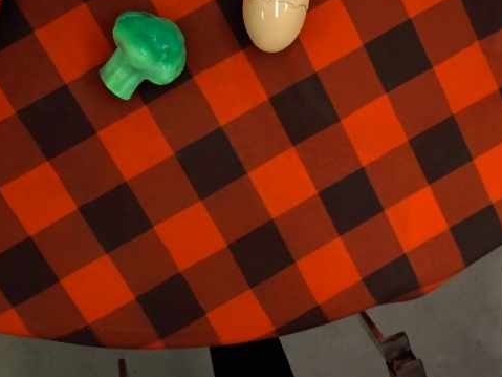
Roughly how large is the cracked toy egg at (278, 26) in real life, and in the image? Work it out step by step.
Physical span: about 3.9 cm
Opposite edges: (244, 20), (299, 31)
Span in pixels = sqrt((299 - 244)^2 + (31 - 20)^2) = 56 px
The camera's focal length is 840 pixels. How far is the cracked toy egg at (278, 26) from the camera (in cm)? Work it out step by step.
Distance from the camera = focal length * physical span / span in pixels = 840 * 3.9 / 56 = 58.5 cm
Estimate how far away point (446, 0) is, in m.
0.626
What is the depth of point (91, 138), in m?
0.605
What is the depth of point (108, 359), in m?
1.427
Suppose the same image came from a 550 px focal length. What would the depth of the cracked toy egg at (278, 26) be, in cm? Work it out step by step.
Distance from the camera = focal length * physical span / span in pixels = 550 * 3.9 / 56 = 38.3 cm
